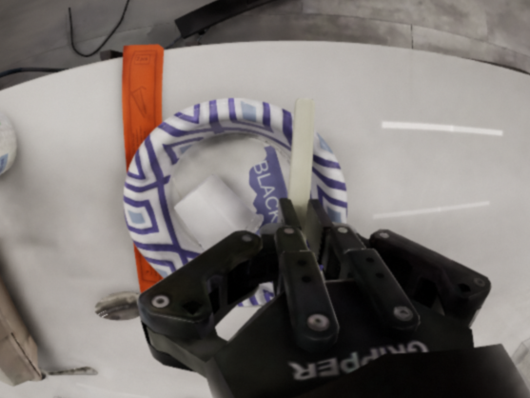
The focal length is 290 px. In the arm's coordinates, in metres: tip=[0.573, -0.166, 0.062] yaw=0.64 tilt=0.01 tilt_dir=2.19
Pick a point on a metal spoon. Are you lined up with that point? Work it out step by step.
Metal spoon: pixel (128, 308)
Spot straight below the gripper: (285, 186)
Offset right in the picture ≈ -0.144 m
Offset up in the picture ≈ -0.132 m
Picture right, in the arm's axes = (cos(yaw), sin(yaw)) = (cos(0.64), sin(0.64)) = (0.802, 0.597)
Picture up, in the arm's axes = (-sin(yaw), cos(yaw)) = (-0.597, 0.802)
Move = offset right · picture right + offset up · picture up = -0.144 · (0.802, 0.597) + (-0.132) · (-0.597, 0.802) = (-0.037, -0.192) m
New position = tip + move = (0.573, -0.166) + (-0.037, -0.192) = (0.536, -0.358) m
Distance to move = √((-0.037)² + (-0.192)²) = 0.196 m
Lined up (within 0.02 m)? 0.196 ≥ 0.02, so no
